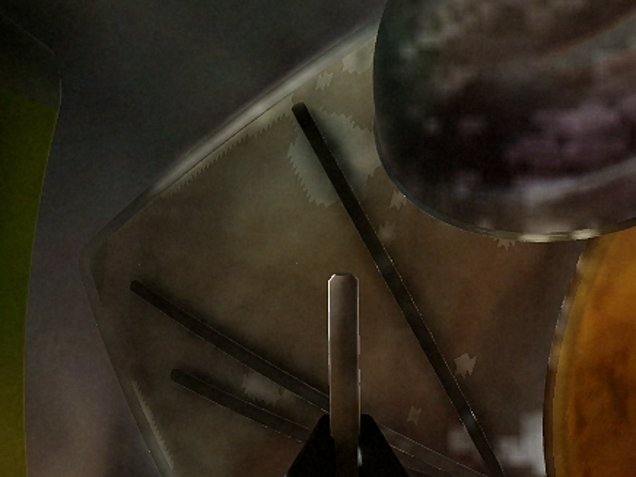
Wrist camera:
- The spot at (425, 24) — depth in cm? Format: JSON
- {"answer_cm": 12.7}
- Work out whether the spot at (260, 409) or the spot at (552, 21) is the more distant one. Format: JSON
- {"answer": "spot at (260, 409)"}
- What's the z-distance of the dark chopstick @ (417, 328) from the camera in cm? Format: JSON
- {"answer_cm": 20.3}
- Give the depth of the spot at (50, 92) relative to the camera. [cm] Format: JSON
- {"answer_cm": 12.2}
- What's the spatial distance between the dark chopstick @ (417, 328) and the spot at (607, 19) in cm? Format: JSON
- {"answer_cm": 14.8}
- If I drew a straight line from the spot at (552, 21) to the spot at (50, 92), how long would it be in cm? Format: JSON
- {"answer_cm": 13.8}
